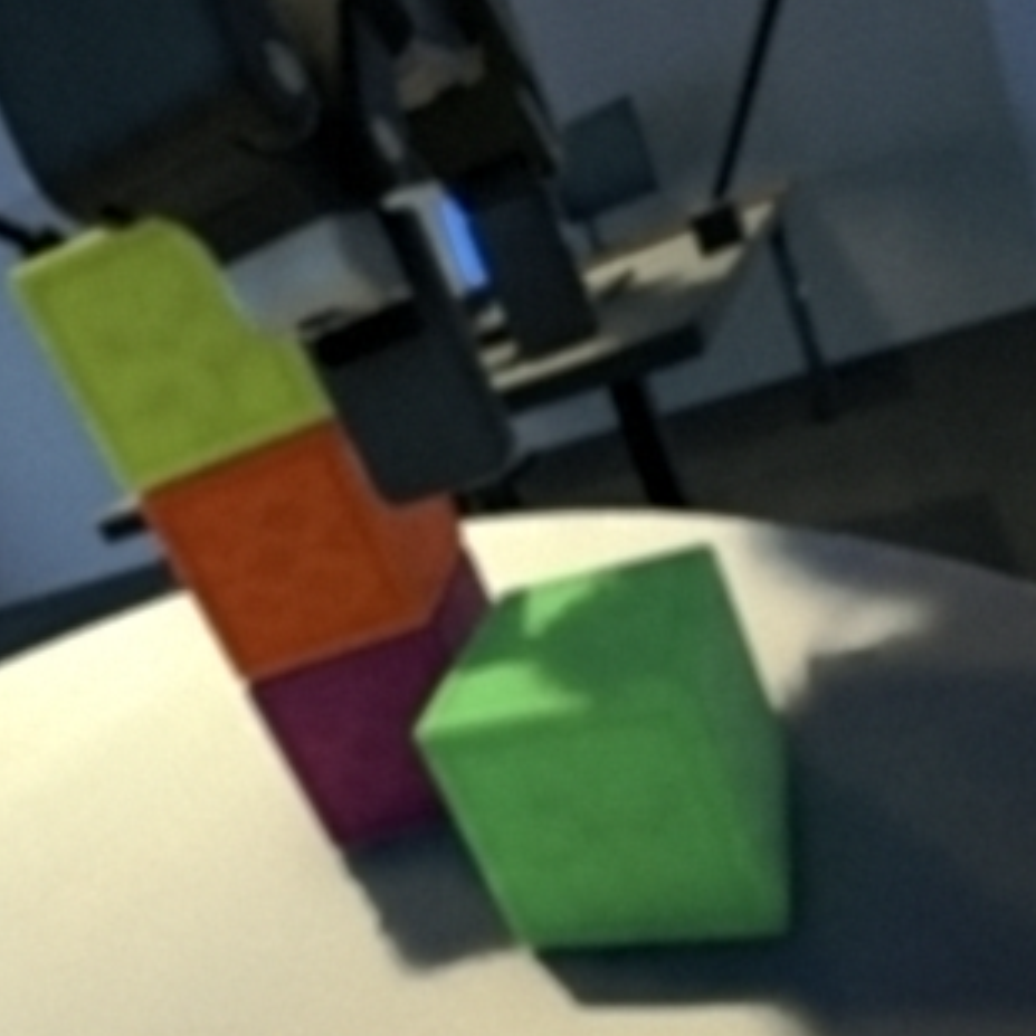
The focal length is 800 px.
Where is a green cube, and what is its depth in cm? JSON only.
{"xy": [558, 702], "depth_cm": 13.7}
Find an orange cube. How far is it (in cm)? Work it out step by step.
Position in the image: (279, 601)
Edges: (269, 439), (352, 646)
Span in pixels = sqrt((352 - 269)**2 + (646 - 439)**2) = 223 px
Physical span ~ 5.3 cm
Depth = focal length * physical span / span in pixels = 800 * 5.3 / 223 = 19.0 cm
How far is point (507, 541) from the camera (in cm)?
39.8
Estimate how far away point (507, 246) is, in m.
0.189
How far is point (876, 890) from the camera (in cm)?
14.4
